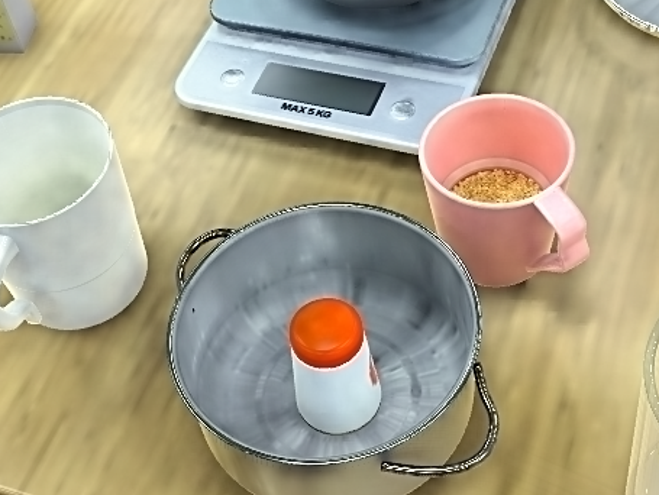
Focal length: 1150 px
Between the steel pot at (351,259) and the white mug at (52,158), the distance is 0.15 meters.
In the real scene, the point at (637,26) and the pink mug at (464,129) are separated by 0.15 meters, point to point.
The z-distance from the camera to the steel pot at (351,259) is 0.50 meters.
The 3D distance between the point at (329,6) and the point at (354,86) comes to 0.05 meters.
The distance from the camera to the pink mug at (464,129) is 0.50 meters.
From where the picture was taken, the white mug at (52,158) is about 0.53 meters away.
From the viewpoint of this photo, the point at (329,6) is 0.60 meters away.
